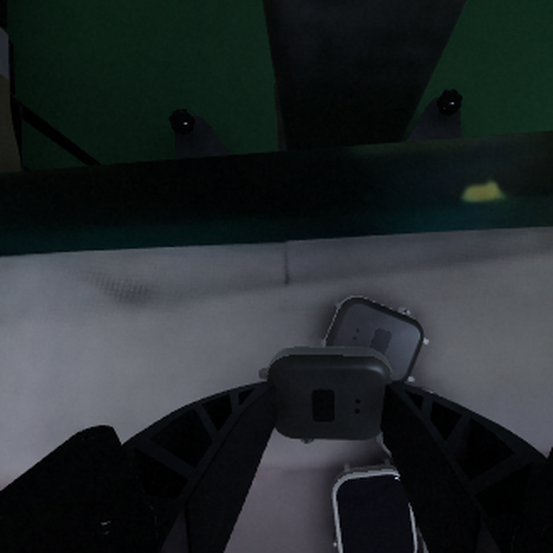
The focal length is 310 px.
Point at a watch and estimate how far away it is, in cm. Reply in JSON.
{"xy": [338, 382], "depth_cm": 10.7}
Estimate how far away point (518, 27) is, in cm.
97.5
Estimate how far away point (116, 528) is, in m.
0.040
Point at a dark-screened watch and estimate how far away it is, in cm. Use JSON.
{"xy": [368, 489], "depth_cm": 14.5}
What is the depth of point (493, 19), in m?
0.976
